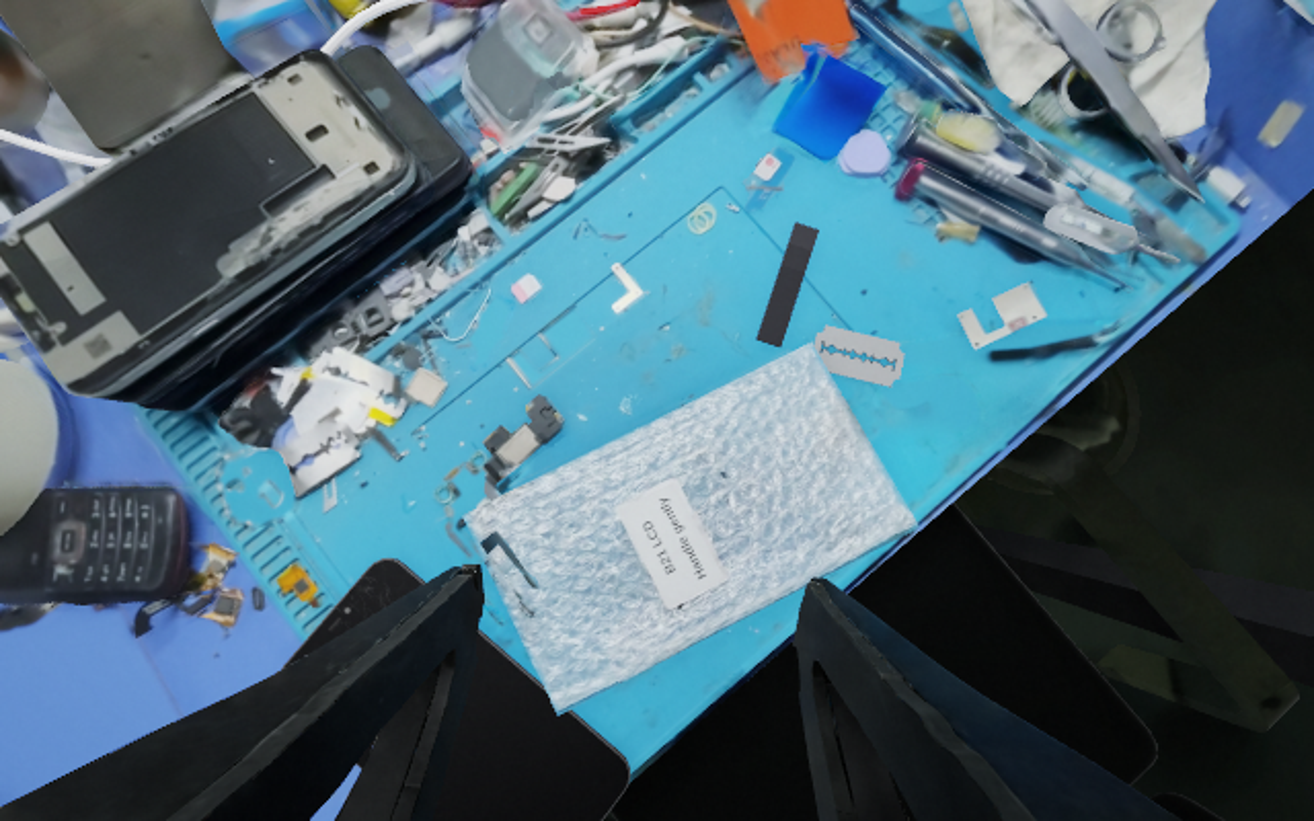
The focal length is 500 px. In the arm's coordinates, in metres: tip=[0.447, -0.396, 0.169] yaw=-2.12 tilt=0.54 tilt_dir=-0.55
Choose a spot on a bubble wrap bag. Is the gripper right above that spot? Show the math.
Bubble wrap bag: pixel (655, 532)
Spot straight below the gripper: (647, 520)
Gap right in the image ≈ 0.004 m
Gap up in the image ≈ -0.005 m
Image right, in the arm's axes = (cos(yaw), sin(yaw)) = (cos(-2.12), sin(-2.12)) = (-0.522, -0.853)
Image up, in the arm's axes = (-sin(yaw), cos(yaw)) = (0.853, -0.522)
Move = gap right × image right + gap up × image up = 0.004 × (-0.522, -0.853) + (-0.005) × (0.853, -0.522) = (-0.006, -0.001) m
Goal = tip + move = (0.447, -0.396) + (-0.006, -0.001) = (0.441, -0.397) m
Length of the move = √((-0.006)² + (-0.001)²) = 0.006 m
Lined up (within 0.02 m)? 0.006 < 0.02, so yes
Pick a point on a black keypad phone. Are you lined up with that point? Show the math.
Black keypad phone: pixel (99, 546)
Spot straight below the gripper: (647, 520)
Gap right in the image ≈ -0.230 m
Gap up in the image ≈ -0.021 m
Image right, in the arm's axes = (cos(yaw), sin(yaw)) = (cos(-2.12), sin(-2.12)) = (-0.522, -0.853)
Image up, in the arm's axes = (-sin(yaw), cos(yaw)) = (0.853, -0.522)
Move = gap right × image right + gap up × image up = -0.230 × (-0.522, -0.853) + (-0.021) × (0.853, -0.522) = (0.102, 0.207) m
Goal = tip + move = (0.447, -0.396) + (0.102, 0.207) = (0.549, -0.189) m
Length of the move = √(0.102² + 0.207²) = 0.231 m
Lined up (within 0.02 m)? 0.231 ≥ 0.02, so no
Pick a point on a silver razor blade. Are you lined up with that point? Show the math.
Silver razor blade: pixel (851, 341)
Spot straight below the gripper: (647, 520)
Gap right in the image ≈ 0.090 m
Gap up in the image ≈ 0.084 m
Image right, in the arm's axes = (cos(yaw), sin(yaw)) = (cos(-2.12), sin(-2.12)) = (-0.522, -0.853)
Image up, in the arm's axes = (-sin(yaw), cos(yaw)) = (0.853, -0.522)
Move = gap right × image right + gap up × image up = 0.090 × (-0.522, -0.853) + 0.084 × (0.853, -0.522) = (0.025, -0.121) m
Goal = tip + move = (0.447, -0.396) + (0.025, -0.121) = (0.472, -0.517) m
Length of the move = √(0.025² + (-0.121)²) = 0.124 m
Lined up (within 0.02 m)? 0.124 ≥ 0.02, so no
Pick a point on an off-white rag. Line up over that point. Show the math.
Off-white rag: pixel (1177, 83)
Spot straight below the gripper: (647, 520)
Gap right in the image ≈ 0.229 m
Gap up in the image ≈ 0.206 m
Image right, in the arm's axes = (cos(yaw), sin(yaw)) = (cos(-2.12), sin(-2.12)) = (-0.522, -0.853)
Image up, in the arm's axes = (-sin(yaw), cos(yaw)) = (0.853, -0.522)
Move = gap right × image right + gap up × image up = 0.229 × (-0.522, -0.853) + 0.206 × (0.853, -0.522) = (0.056, -0.303) m
Goal = tip + move = (0.447, -0.396) + (0.056, -0.303) = (0.503, -0.699) m
Length of the move = √(0.056² + (-0.303)²) = 0.308 m
Lined up before the move (within 0.02 m)? 0.308 ≥ 0.02, so no
